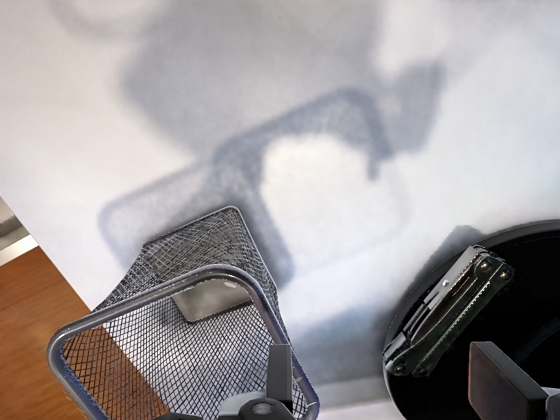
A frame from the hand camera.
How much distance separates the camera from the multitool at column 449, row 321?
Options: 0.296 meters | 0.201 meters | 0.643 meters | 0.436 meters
0.296 meters
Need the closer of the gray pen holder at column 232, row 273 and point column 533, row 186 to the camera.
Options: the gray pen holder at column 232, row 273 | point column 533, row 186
the gray pen holder at column 232, row 273
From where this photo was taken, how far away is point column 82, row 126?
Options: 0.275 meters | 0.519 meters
0.275 meters
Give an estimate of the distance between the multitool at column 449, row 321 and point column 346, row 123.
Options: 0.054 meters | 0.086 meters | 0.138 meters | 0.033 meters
0.138 meters
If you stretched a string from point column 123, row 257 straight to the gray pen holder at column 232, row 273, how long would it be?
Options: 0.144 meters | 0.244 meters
0.144 meters
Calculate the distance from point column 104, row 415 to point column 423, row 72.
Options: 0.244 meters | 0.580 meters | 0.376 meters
0.244 meters
